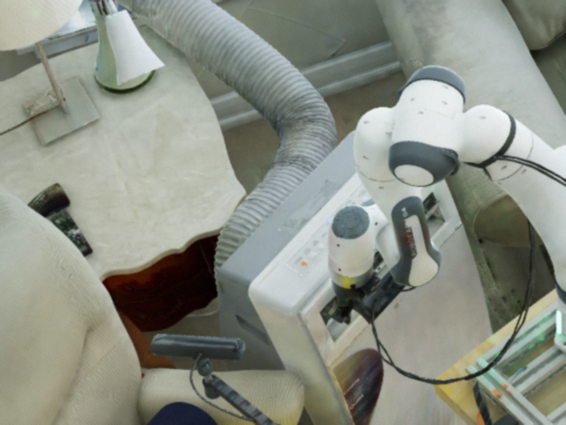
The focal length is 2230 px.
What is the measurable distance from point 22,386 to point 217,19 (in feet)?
3.810

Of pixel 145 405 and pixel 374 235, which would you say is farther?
pixel 145 405

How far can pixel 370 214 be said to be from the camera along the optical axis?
412.9 cm

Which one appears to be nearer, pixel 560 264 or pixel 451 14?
pixel 560 264

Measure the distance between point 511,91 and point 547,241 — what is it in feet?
3.043

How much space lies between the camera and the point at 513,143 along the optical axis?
12.464 feet

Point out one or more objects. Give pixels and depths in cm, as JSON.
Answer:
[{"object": "desk lamp", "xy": [116, 33], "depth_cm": 487.5}, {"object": "black handset", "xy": [45, 202], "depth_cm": 495.1}]

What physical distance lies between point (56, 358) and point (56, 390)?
65 millimetres

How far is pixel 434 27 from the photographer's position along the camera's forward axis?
4.928 metres

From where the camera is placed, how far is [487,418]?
13.596ft

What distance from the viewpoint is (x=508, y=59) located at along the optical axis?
4850 millimetres

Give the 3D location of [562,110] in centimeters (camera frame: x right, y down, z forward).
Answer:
(61.1, -22.4, 488.0)

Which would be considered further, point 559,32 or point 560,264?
point 559,32

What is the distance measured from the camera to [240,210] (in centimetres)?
477.8

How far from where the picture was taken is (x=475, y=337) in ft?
15.965

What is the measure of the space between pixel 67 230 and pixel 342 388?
778 millimetres

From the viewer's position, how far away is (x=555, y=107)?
4828 mm

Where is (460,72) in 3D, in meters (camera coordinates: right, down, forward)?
(0.384, -0.304, 4.828)
